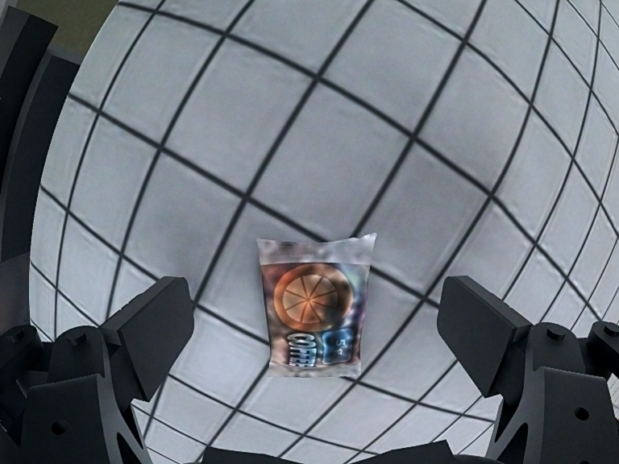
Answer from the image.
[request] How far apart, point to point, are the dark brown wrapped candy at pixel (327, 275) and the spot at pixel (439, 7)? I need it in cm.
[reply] 11.3 cm
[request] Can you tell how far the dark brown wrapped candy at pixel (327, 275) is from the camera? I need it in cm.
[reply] 9.2 cm
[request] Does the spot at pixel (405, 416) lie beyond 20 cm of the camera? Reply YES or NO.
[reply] NO
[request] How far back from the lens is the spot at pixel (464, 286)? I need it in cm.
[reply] 7.2 cm
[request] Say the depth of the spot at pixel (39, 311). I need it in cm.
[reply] 10.6 cm
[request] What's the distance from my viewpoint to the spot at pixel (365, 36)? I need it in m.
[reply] 0.079 m
